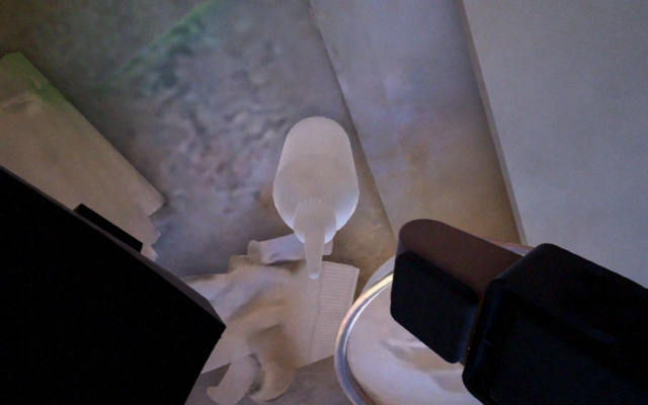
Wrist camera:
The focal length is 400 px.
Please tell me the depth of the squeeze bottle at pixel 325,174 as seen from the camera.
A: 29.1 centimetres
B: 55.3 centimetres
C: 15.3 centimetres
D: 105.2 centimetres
C: 15.3 centimetres
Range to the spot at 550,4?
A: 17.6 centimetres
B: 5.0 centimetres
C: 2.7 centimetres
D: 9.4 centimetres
A: 17.6 centimetres
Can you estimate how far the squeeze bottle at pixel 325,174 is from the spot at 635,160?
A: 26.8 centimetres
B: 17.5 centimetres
B: 17.5 centimetres
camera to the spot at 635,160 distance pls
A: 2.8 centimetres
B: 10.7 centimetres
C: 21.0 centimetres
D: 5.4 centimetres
C: 21.0 centimetres
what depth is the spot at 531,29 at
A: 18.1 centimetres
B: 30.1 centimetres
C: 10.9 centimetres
A: 18.1 centimetres
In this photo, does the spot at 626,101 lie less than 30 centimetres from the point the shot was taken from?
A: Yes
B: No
A: Yes
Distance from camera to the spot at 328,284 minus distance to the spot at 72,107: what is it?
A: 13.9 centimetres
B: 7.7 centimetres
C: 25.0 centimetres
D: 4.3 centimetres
D: 4.3 centimetres
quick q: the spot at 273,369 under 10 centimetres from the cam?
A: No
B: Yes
A: No
